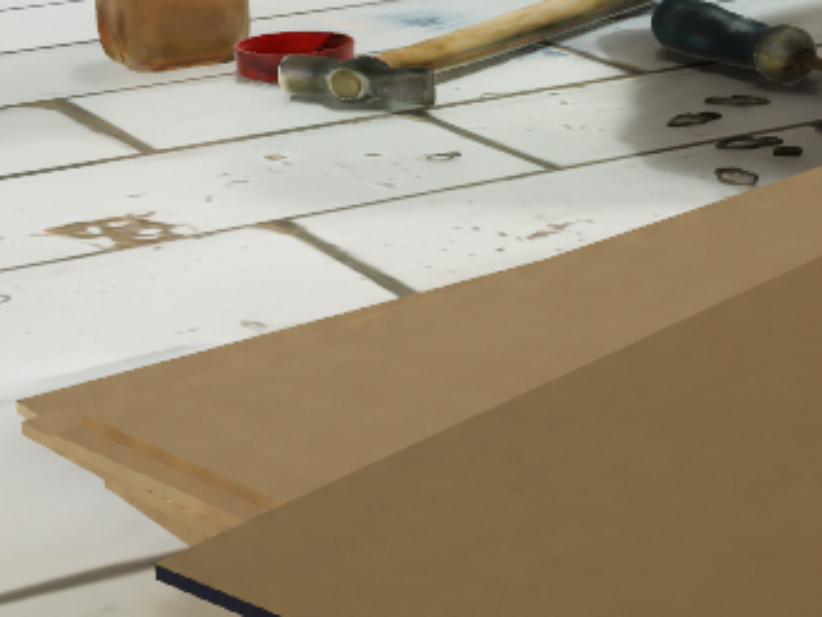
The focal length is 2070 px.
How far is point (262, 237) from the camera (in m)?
0.80
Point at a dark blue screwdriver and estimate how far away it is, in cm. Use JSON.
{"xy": [730, 37], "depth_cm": 102.2}
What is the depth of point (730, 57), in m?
1.03
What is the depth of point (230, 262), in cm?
76.6
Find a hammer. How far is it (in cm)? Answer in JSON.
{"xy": [418, 86], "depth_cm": 97.7}
